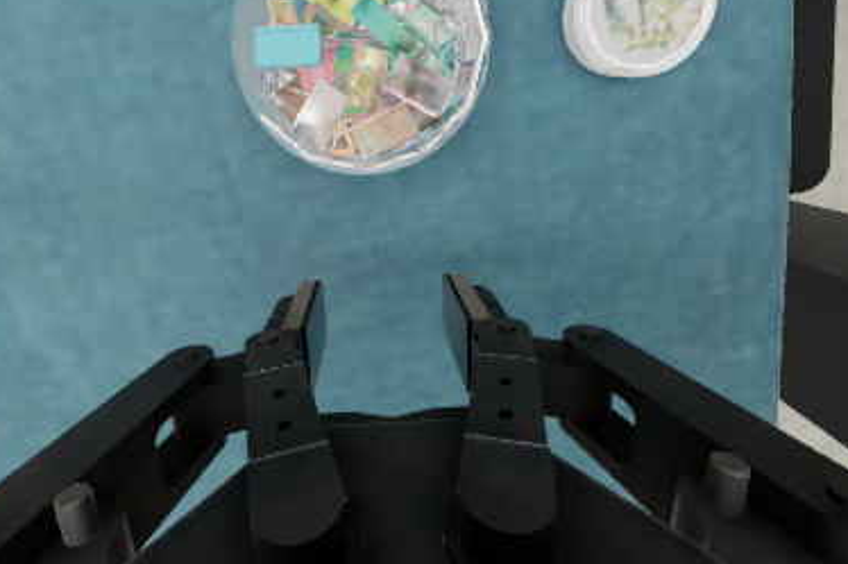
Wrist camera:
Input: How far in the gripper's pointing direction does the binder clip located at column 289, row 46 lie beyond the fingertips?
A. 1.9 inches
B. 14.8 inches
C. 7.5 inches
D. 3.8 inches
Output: A
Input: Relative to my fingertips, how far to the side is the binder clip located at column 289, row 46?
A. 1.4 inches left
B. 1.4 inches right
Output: A
